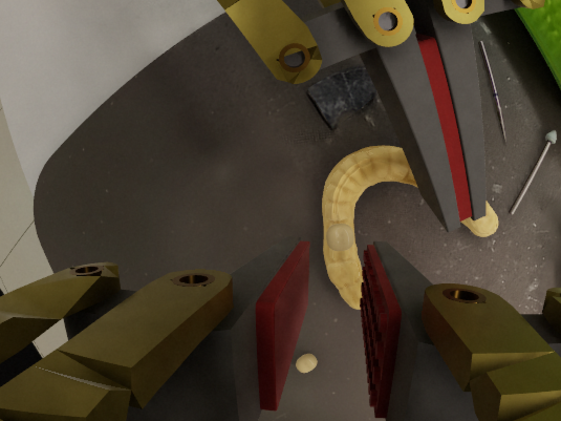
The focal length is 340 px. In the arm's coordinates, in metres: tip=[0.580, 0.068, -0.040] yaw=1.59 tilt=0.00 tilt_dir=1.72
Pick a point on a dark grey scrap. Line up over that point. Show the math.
Dark grey scrap: at (333, 90)
Spot straight below the gripper: (336, 261)
Error right in the image ≈ -0.004 m
Error up in the image ≈ 0.065 m
Image right, in the arm's axes = (cos(yaw), sin(yaw)) = (cos(1.59), sin(1.59)) = (-0.019, 1.000)
Image up, in the arm's axes = (-sin(yaw), cos(yaw)) = (-1.000, -0.019)
Move = error right × image right + error up × image up = -0.004 × (-0.019, 1.000) + 0.065 × (-1.000, -0.019) = (-0.065, -0.005) m
New position = tip + move = (0.580, 0.068) + (-0.065, -0.005) = (0.515, 0.063) m
Distance to move = √((-0.065)² + (-0.005)²) = 0.065 m
Lined up already (within 0.02 m)? 0.065 ≥ 0.02, so no
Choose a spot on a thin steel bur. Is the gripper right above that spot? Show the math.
Thin steel bur: at (490, 76)
Spot straight below the gripper: (336, 261)
Error right in the image ≈ 0.061 m
Error up in the image ≈ 0.079 m
Image right, in the arm's axes = (cos(yaw), sin(yaw)) = (cos(1.59), sin(1.59)) = (-0.019, 1.000)
Image up, in the arm's axes = (-sin(yaw), cos(yaw)) = (-1.000, -0.019)
Move = error right × image right + error up × image up = 0.061 × (-0.019, 1.000) + 0.079 × (-1.000, -0.019) = (-0.080, 0.059) m
New position = tip + move = (0.580, 0.068) + (-0.080, 0.059) = (0.500, 0.127) m
Distance to move = √((-0.080)² + 0.059²) = 0.099 m
Lined up (within 0.02 m)? 0.099 ≥ 0.02, so no
